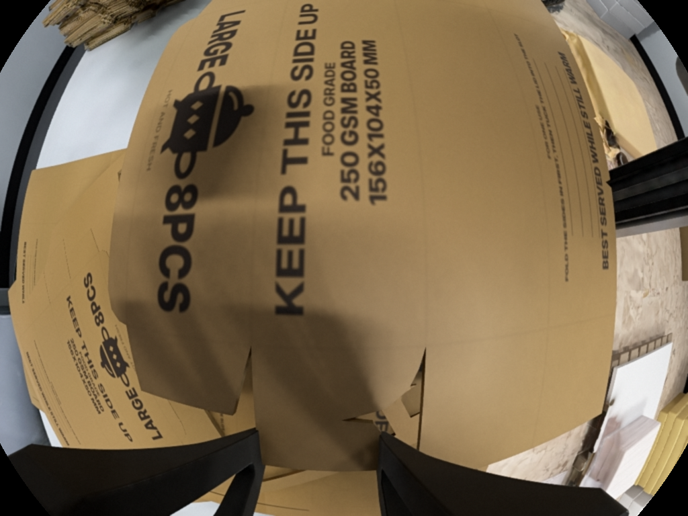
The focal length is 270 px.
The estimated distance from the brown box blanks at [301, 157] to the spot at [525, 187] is 81 millimetres.
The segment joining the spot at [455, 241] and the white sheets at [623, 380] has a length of 1772 millimetres.
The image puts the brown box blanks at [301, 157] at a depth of 83 millimetres.
